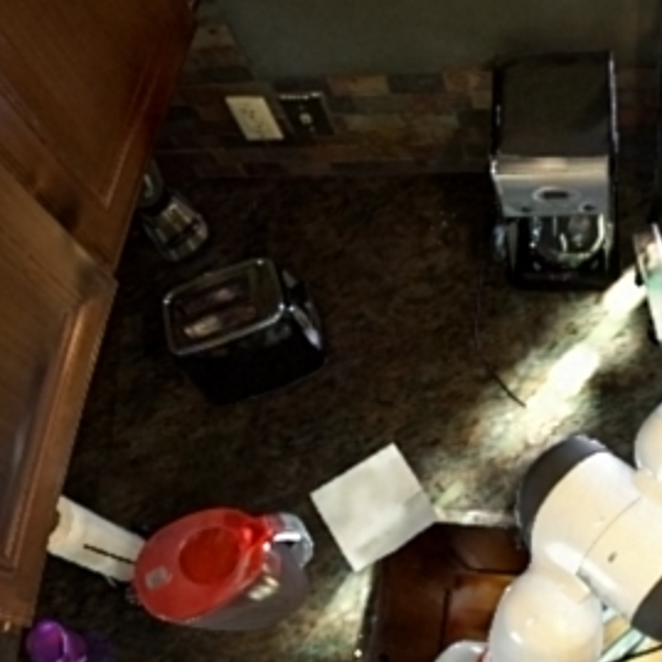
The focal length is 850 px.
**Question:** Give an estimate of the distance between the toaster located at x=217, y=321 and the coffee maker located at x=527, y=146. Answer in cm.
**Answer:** 58.9

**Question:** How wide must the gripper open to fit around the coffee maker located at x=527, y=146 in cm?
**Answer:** 17.2

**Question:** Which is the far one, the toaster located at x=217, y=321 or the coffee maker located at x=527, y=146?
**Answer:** toaster

